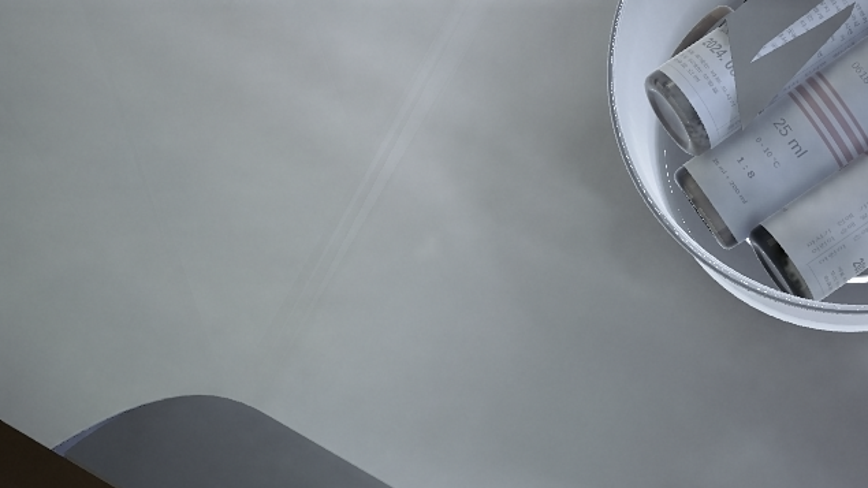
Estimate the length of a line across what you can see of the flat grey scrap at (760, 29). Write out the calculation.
True span ≈ 2.1 cm
Endpoints: (738, 8), (801, 68)
Span in the image = √((801 - 738)² + (68 - 8)²) = 87 px
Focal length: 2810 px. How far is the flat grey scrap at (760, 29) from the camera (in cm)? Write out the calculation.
Depth = focal length × true span / span in the image = 2810 × 2.1 / 87 = 67.8 cm
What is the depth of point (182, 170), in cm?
73.5
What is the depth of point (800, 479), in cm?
71.1
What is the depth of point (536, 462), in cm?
71.6
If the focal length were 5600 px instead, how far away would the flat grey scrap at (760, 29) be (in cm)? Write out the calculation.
Depth = focal length × true span / span in the image = 5600 × 2.1 / 87 = 135.2 cm
